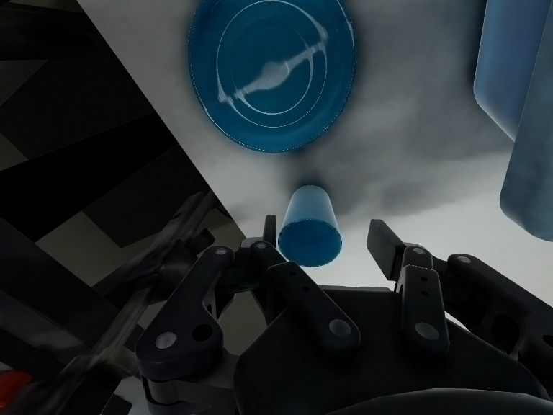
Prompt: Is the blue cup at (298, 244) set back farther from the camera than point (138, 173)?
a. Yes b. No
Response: b.

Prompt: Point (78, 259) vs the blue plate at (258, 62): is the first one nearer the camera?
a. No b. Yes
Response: a.

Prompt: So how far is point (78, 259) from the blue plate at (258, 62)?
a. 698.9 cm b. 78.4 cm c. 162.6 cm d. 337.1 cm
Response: c.

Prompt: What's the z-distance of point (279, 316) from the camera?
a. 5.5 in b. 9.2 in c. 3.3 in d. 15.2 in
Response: c.

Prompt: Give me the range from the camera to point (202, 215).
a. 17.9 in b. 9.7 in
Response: b.

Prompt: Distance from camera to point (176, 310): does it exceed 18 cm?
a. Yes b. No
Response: b.

